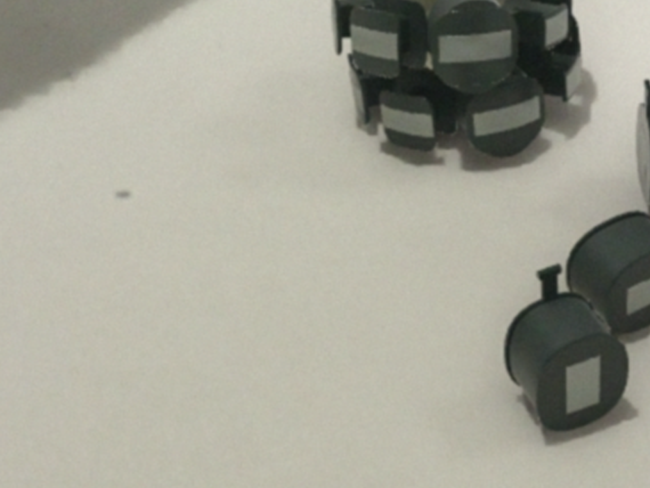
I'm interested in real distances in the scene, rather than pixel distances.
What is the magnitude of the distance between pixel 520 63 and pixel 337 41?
6.7 centimetres

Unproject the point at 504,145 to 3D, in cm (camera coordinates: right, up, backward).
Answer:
(6.3, 3.4, -49.5)

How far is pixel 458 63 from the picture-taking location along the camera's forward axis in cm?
46.7

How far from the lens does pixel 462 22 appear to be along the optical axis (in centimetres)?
46.1

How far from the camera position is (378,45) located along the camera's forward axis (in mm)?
474

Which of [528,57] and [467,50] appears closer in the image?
[467,50]

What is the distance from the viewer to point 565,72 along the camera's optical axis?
496mm

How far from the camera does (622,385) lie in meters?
0.398

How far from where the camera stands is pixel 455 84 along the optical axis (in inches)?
18.53

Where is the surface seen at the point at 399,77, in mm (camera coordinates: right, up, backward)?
(27, 59, -506)

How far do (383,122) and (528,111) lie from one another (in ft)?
0.168

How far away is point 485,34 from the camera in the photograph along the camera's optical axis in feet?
1.520

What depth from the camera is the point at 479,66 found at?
0.468 metres

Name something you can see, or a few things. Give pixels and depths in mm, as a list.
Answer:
- loose coil (579,378): 389 mm

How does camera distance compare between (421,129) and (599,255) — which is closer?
(599,255)

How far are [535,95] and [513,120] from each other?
0.037 feet
